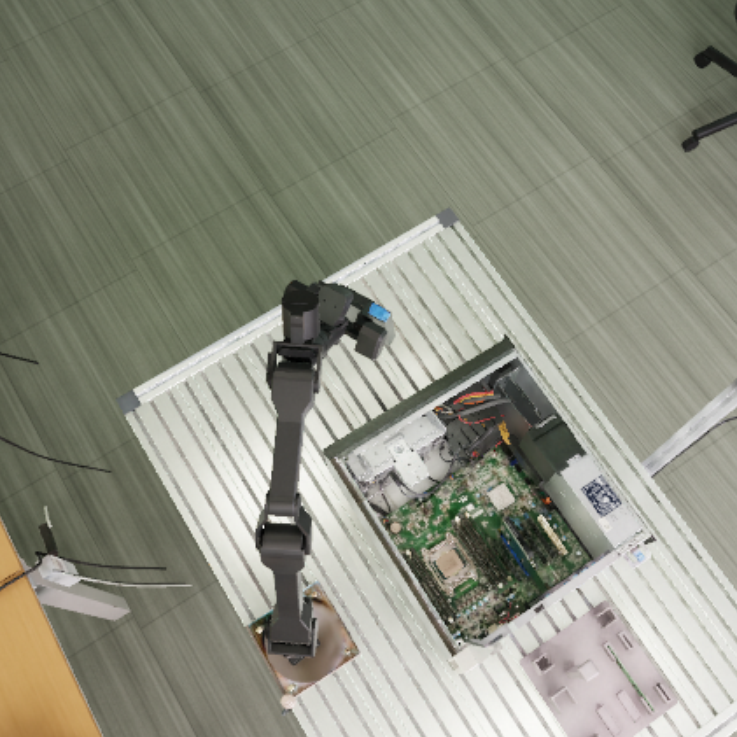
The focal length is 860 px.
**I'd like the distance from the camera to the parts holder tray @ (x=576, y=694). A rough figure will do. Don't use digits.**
one hundred fifty-eight centimetres

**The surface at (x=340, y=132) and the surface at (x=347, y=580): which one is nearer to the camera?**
the surface at (x=347, y=580)

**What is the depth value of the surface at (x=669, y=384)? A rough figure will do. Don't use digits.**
two hundred sixty-two centimetres

